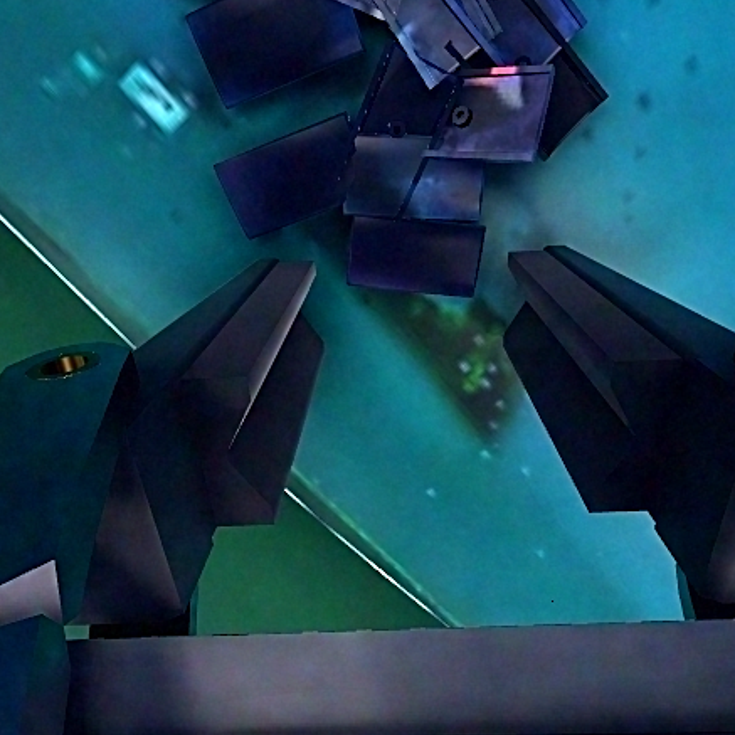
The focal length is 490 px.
Tell me which of pixel (375, 537) and the small rectangular plate at pixel (443, 251) sits nearer to the lens.
the small rectangular plate at pixel (443, 251)
What's the straight distance from pixel (157, 387) over to the small rectangular plate at pixel (443, 251) in meters?
about 0.067 m
Which of pixel (416, 266) and pixel (342, 522) is at the greater distance from the camera?
pixel (342, 522)
At what distance from the camera does pixel (157, 387) appear in meters?
about 0.052 m
What depth does the camera see pixel (507, 286) at in meters?
about 0.107 m
Does pixel (643, 63) lie beyond 0.2 m of the camera? (yes/no)
no
In this picture, how far from the camera is pixel (49, 283) in meters?
about 0.112 m
what's the real distance pixel (375, 537) to pixel (416, 266)
Report lengths in meters.
about 0.079 m
